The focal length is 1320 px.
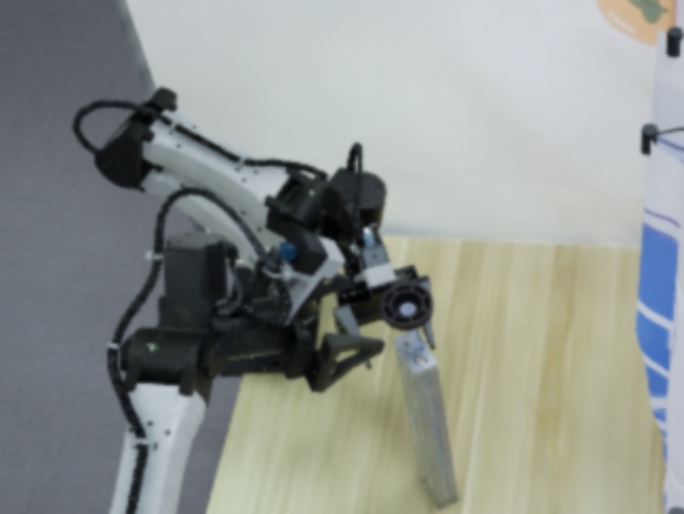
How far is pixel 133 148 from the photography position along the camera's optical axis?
1.681 meters

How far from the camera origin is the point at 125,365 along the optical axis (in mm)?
1252

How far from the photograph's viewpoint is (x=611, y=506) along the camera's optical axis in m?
1.646

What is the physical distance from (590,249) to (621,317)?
0.430 ft

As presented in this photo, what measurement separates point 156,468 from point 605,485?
70.2cm

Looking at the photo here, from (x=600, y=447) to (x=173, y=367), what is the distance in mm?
701

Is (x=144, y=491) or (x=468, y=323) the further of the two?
(x=468, y=323)

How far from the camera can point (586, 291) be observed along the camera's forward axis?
1.867m

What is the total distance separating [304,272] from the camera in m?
1.294

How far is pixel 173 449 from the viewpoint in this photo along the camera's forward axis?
119.5 centimetres

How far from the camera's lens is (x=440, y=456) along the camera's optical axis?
1605 mm

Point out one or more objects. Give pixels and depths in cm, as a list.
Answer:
- silver aluminium post (415, 394): 149.0 cm

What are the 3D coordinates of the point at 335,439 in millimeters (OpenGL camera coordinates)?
(-8, -244, -1772)

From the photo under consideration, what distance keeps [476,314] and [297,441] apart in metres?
0.313

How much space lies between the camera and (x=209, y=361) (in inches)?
48.59

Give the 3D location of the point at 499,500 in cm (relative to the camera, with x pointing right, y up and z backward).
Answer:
(20.2, -31.2, -167.6)

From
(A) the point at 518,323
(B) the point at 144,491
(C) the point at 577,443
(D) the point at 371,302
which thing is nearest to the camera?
(B) the point at 144,491

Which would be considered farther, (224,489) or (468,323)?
(468,323)
